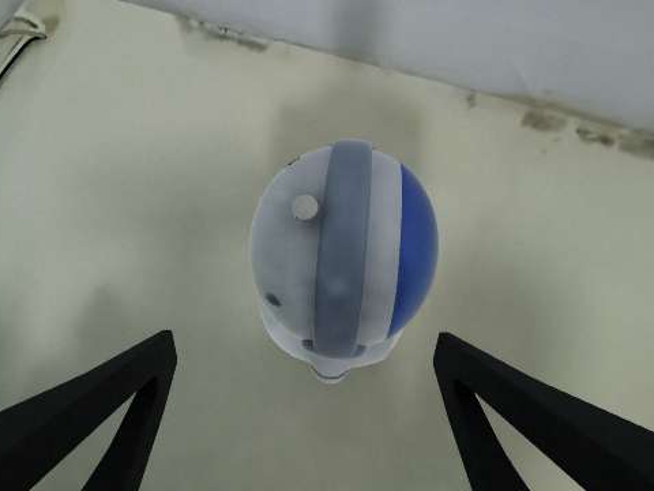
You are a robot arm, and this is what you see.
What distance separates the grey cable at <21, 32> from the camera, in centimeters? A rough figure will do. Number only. 40
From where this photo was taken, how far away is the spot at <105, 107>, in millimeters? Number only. 373
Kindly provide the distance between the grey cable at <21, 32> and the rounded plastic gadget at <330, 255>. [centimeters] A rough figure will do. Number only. 57
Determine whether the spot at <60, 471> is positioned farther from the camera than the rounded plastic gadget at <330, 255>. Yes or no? yes
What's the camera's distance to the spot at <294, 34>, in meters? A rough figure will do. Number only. 0.36
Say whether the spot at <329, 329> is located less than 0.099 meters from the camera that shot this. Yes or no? no
